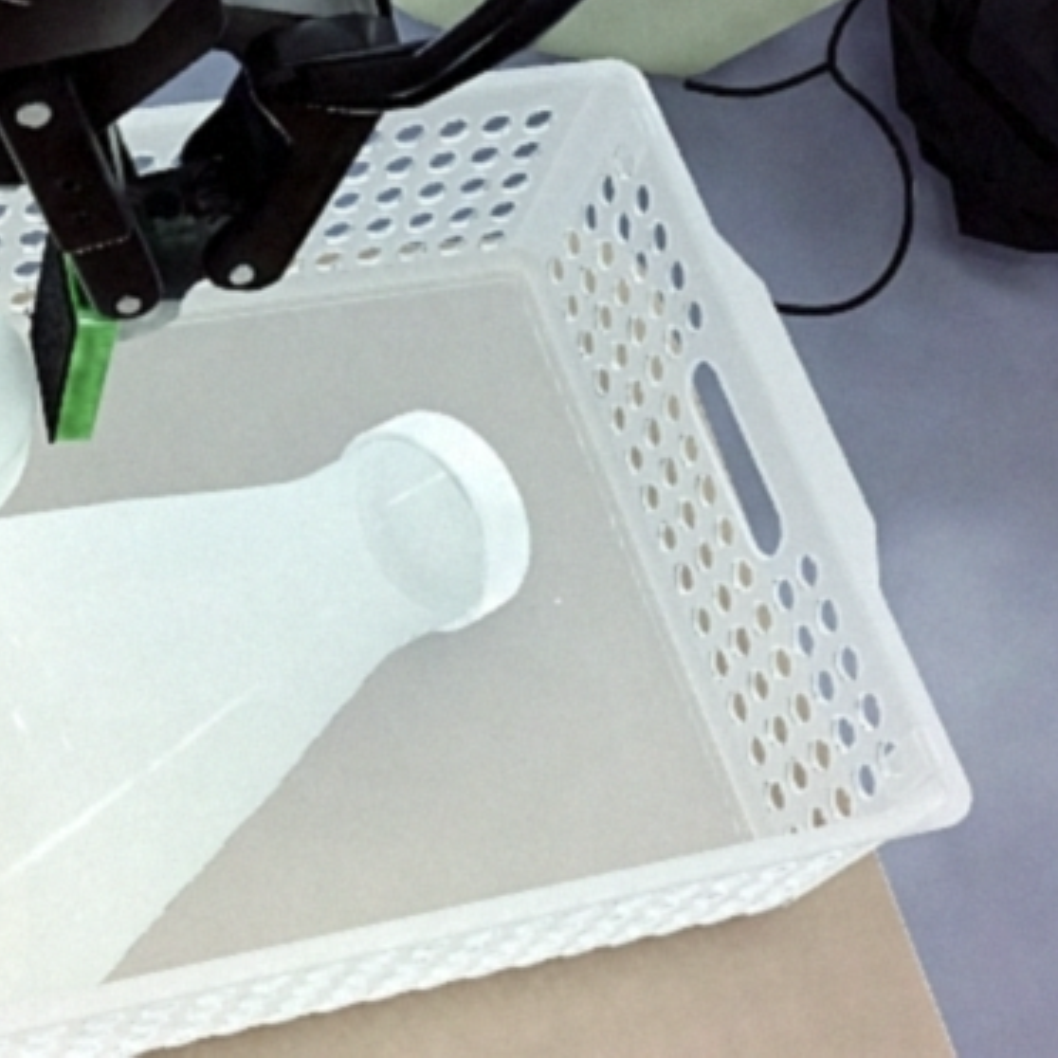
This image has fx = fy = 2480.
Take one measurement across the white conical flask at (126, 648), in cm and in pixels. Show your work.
True span ≈ 8.4 cm
Endpoints: (98, 504), (175, 898)
Span in pixels = √((175 - 98)² + (898 - 504)²) = 401 px
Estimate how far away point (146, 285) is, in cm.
40.4
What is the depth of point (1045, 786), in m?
1.69
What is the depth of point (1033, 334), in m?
1.91
